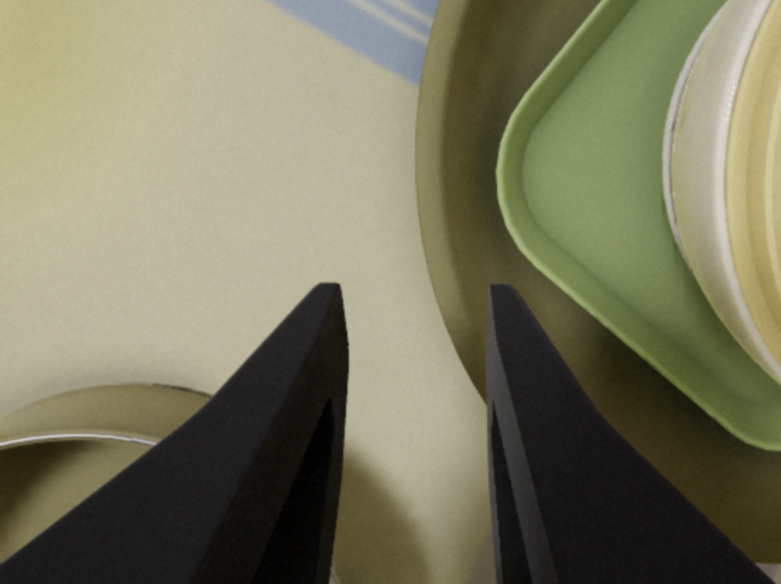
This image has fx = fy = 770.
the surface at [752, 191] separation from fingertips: 7.0 cm.
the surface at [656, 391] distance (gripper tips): 13.8 cm.
